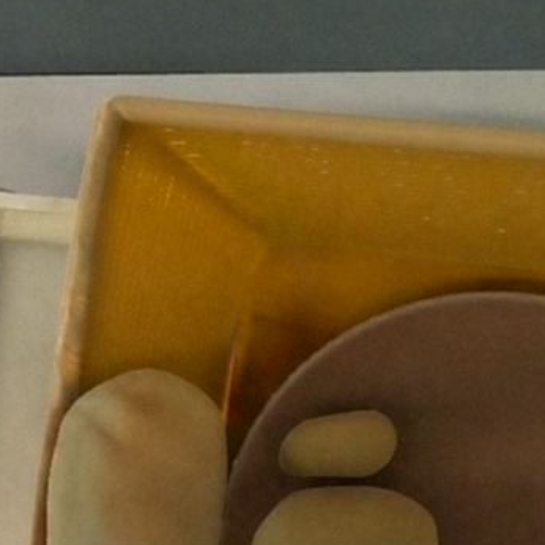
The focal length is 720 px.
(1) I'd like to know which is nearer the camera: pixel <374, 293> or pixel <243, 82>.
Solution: pixel <374, 293>
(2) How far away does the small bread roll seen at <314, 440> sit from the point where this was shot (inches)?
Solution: 9.7
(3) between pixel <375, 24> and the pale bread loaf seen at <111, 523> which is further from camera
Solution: pixel <375, 24>
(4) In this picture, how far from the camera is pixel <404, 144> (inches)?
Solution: 8.7
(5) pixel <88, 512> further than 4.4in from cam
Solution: yes
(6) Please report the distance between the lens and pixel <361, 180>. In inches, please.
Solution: 9.8
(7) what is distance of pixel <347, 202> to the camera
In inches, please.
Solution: 10.3
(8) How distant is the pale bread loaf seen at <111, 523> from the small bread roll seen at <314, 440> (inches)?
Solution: 2.8
